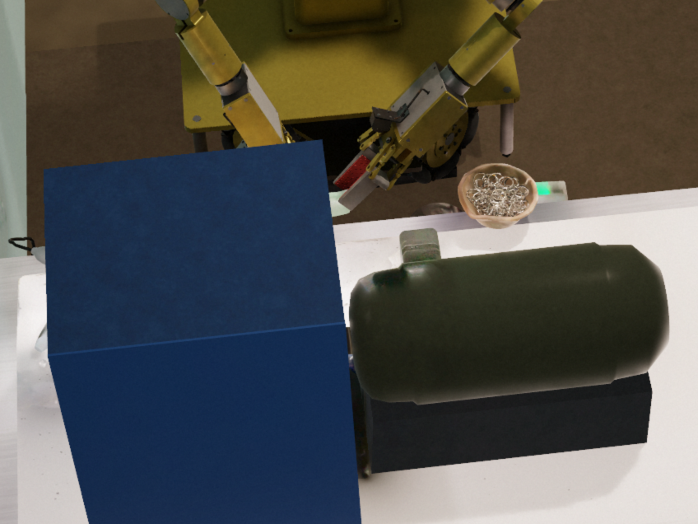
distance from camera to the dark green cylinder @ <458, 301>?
Approx. 2.82 meters.
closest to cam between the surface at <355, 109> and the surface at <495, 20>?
The surface at <495, 20>.
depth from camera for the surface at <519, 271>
Approx. 2.85 meters.
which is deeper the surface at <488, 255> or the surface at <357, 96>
The surface at <357, 96>.
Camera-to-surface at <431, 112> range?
Approx. 3.02 meters.
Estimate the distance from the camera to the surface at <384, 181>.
Approx. 3.06 meters.
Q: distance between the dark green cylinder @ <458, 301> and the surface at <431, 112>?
Approx. 0.31 meters.
